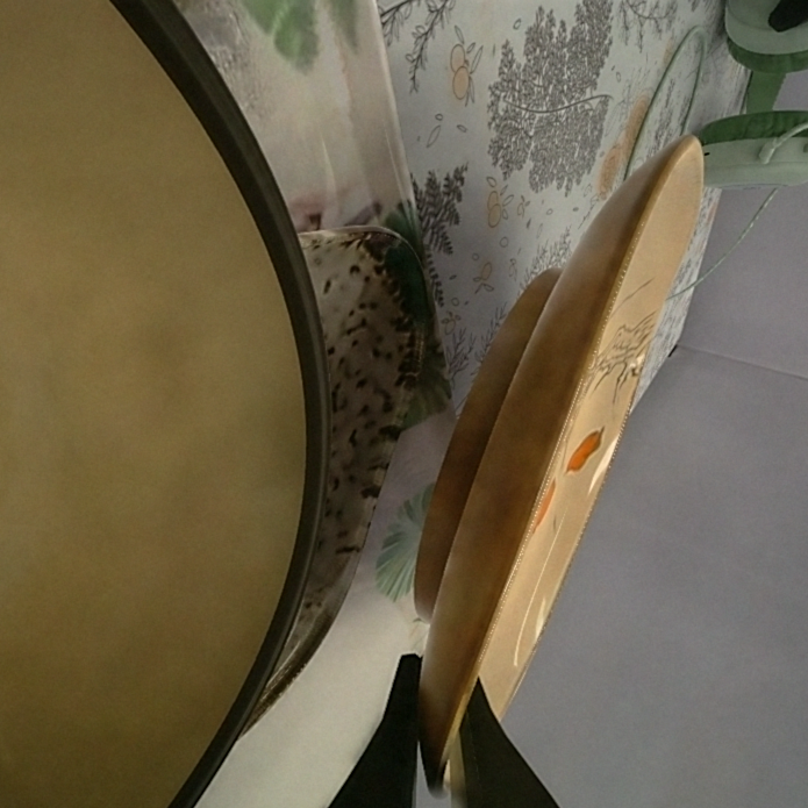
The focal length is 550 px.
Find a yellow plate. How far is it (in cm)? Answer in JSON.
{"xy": [570, 351], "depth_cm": 10.0}
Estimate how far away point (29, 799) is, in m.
0.085
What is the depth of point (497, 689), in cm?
21.7
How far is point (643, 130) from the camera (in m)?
0.353
